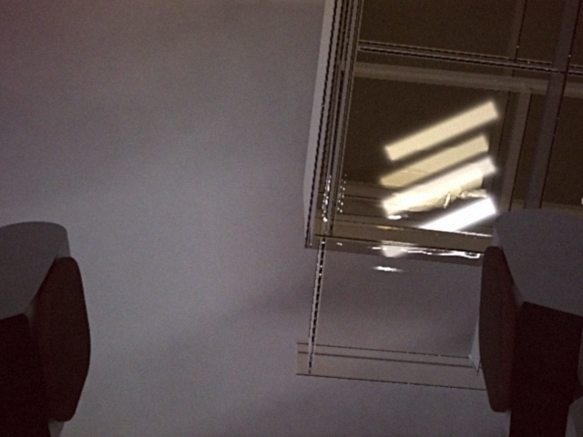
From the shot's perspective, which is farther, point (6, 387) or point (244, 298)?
point (244, 298)

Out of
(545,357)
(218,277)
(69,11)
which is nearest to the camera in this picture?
(545,357)

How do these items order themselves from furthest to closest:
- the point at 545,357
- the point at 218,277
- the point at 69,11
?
1. the point at 218,277
2. the point at 69,11
3. the point at 545,357

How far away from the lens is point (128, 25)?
1.110ft

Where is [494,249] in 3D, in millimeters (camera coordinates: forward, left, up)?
(165, -43, -7)

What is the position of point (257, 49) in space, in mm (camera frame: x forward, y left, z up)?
(340, 15, 74)

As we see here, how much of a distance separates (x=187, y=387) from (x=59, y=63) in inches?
6.54

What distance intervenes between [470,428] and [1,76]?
281 millimetres

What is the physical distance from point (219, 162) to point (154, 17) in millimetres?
70

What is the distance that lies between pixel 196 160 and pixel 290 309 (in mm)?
85

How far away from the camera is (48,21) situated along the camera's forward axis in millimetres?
338

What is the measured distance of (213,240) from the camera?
1.194ft

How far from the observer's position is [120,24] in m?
0.338

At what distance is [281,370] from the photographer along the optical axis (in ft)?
1.251

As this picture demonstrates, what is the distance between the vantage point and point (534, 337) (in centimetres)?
14.2

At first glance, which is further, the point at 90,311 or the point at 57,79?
the point at 90,311

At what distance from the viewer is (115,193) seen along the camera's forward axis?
1.176 feet

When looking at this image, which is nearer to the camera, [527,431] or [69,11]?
[527,431]

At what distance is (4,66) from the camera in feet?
1.128

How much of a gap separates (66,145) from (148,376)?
12.0 centimetres

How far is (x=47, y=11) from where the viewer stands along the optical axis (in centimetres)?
33.7

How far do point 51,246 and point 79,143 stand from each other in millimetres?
190

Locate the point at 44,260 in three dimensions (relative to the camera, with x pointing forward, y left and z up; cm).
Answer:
(16.5, 5.3, -0.9)
